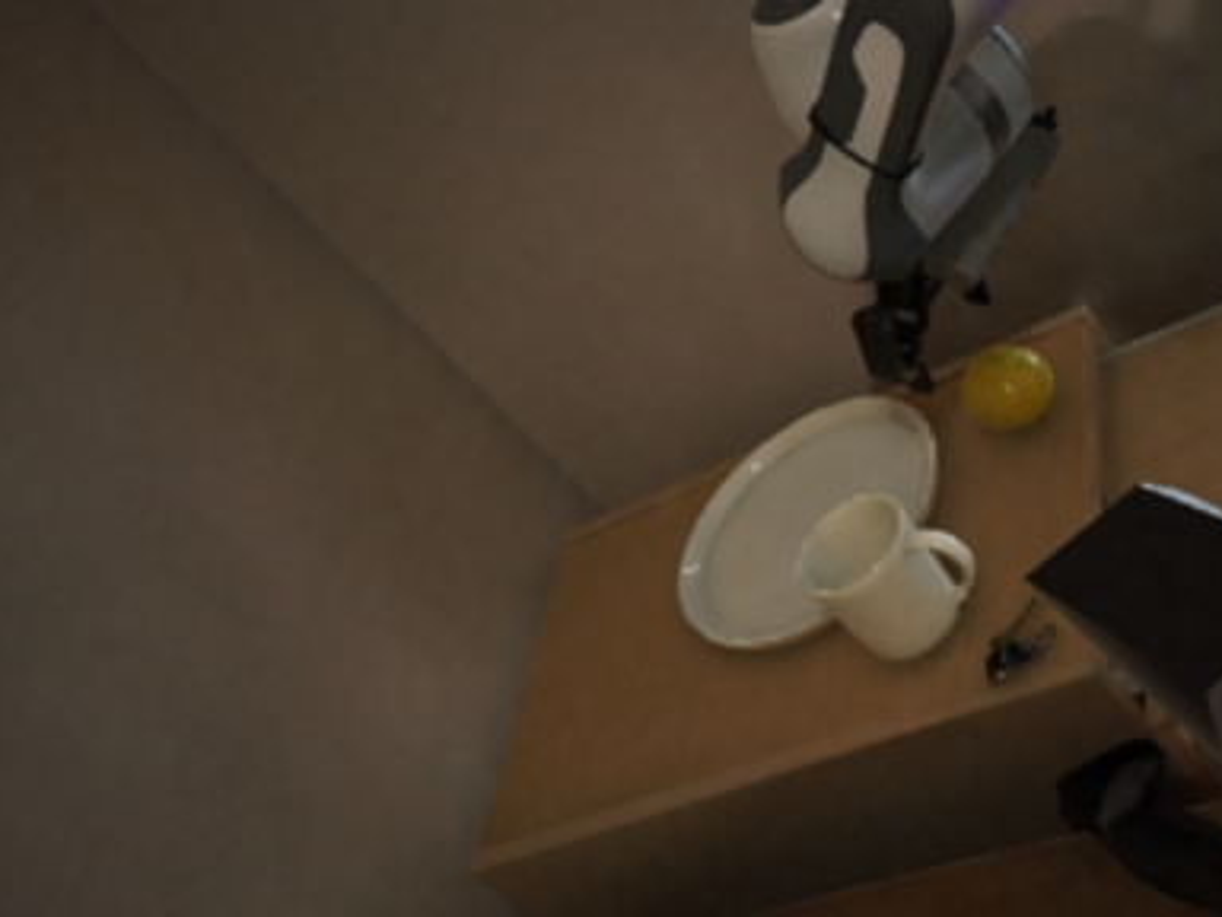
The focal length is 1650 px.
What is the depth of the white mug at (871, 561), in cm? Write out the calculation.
True size ≈ 12.5 cm
Endpoints: (818, 522), (953, 623)
Apparent size = √((953 − 818)² + (623 − 522)²) = 169 px
Depth = focal length × true size / apparent size = 1650 × 12.5 / 169 = 122.0 cm
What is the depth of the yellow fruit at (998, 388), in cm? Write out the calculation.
True size ≈ 7.2 cm
Endpoints: (961, 388), (1053, 388)
Apparent size = 1053 − 961 = 92 px
Depth = focal length × true size / apparent size = 1650 × 7.2 / 92 = 129.1 cm
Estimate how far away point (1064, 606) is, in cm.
42.7
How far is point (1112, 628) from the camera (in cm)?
40.9
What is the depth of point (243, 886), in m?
1.22
